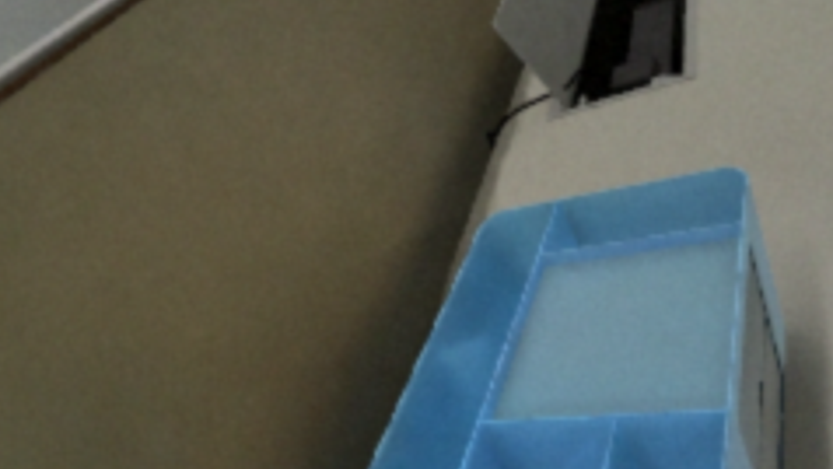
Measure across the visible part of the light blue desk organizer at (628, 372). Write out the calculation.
Actual span ≈ 17.4 cm
Opposite edges: (392, 420), (784, 420)
Span in pixels = 784 - 392 = 392 px
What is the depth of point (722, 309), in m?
0.300
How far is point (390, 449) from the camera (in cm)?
31.6
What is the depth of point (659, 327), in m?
0.307
